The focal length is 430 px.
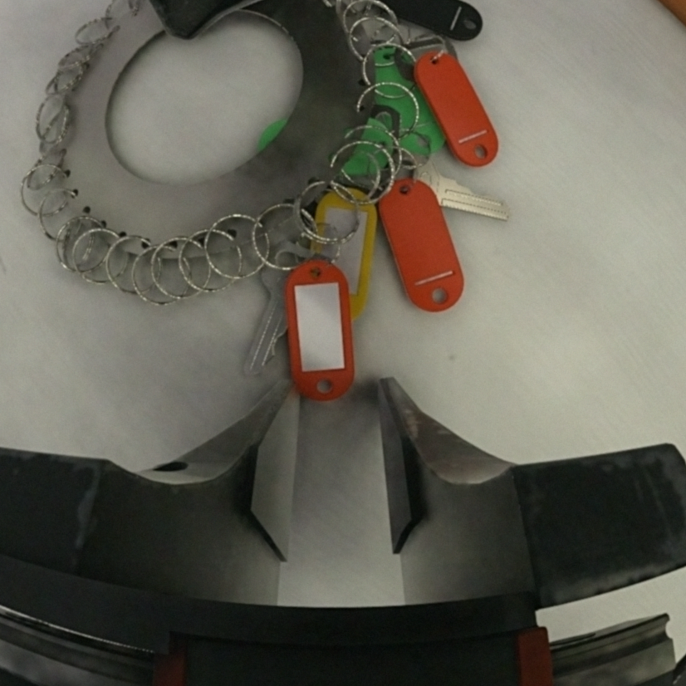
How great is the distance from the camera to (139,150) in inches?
5.93

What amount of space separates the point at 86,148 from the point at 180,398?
0.11m

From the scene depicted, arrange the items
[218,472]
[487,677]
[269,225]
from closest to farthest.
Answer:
1. [487,677]
2. [218,472]
3. [269,225]

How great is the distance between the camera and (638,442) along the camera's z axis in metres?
0.15

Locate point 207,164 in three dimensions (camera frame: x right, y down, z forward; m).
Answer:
(-0.053, -0.070, 0.151)

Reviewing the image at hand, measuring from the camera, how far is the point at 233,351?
0.15 m

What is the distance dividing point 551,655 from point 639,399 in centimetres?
16.7

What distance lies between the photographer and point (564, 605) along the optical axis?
6.24 inches

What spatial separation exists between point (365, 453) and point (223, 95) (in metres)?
0.15

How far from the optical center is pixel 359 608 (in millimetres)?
27

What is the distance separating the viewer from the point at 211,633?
0.03 meters

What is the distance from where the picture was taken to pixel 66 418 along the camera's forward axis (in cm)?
15.6

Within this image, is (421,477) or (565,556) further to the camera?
(421,477)

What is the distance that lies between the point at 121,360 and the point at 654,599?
289mm

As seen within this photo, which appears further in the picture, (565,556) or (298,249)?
(298,249)

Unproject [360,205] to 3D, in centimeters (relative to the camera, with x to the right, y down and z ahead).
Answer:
(0.6, -4.9, 14.6)

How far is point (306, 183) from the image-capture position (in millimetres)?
140
